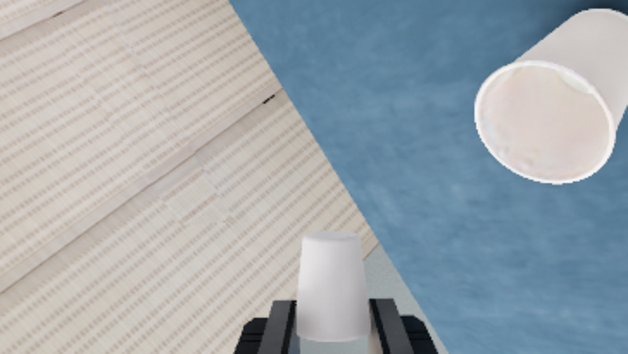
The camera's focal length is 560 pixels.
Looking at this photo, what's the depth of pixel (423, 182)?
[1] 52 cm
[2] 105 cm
1
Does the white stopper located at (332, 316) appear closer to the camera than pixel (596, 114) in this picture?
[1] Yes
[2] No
1
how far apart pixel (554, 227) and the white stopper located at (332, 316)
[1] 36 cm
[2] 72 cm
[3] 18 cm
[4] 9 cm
1
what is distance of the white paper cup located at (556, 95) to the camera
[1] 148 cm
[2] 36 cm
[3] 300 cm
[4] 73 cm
2
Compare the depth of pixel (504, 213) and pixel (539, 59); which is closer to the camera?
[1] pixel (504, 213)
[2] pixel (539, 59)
2
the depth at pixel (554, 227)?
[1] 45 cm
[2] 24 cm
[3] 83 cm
1
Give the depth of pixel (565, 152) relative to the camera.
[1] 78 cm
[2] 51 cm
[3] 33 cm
3
